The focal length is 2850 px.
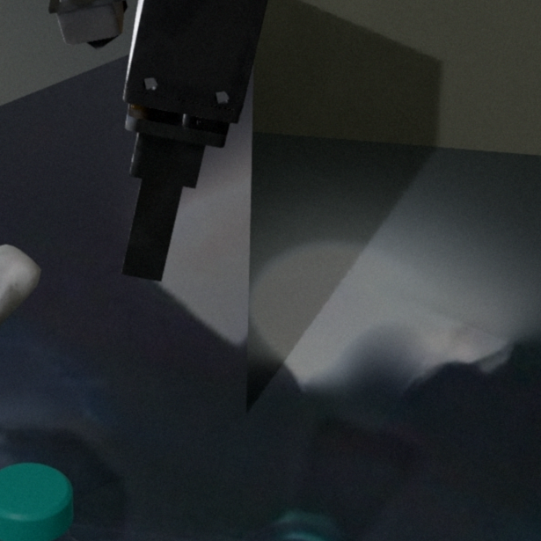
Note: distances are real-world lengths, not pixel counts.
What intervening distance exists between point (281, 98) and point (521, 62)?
233 millimetres

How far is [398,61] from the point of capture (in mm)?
2682

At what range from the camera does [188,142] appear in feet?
3.54

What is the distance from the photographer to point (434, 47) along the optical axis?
2.67 m

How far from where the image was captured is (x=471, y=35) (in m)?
2.66

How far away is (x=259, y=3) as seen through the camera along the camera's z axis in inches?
40.09

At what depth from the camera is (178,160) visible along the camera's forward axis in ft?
3.56

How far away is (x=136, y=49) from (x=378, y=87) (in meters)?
1.68

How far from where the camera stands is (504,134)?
8.899 ft

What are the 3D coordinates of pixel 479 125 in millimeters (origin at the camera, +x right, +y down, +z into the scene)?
(199, -138, 2710)

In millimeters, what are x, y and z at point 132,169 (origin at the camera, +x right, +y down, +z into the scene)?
(-53, -39, 1089)

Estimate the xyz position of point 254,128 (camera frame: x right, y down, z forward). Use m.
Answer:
(-0.015, -0.136, 2.743)

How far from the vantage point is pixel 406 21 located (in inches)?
104.59

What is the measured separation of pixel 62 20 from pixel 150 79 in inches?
2.79

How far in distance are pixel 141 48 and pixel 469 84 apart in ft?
5.50

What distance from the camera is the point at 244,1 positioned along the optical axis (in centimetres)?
101.8

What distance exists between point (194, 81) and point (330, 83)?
1672 millimetres

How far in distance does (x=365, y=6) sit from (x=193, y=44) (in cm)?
163.7
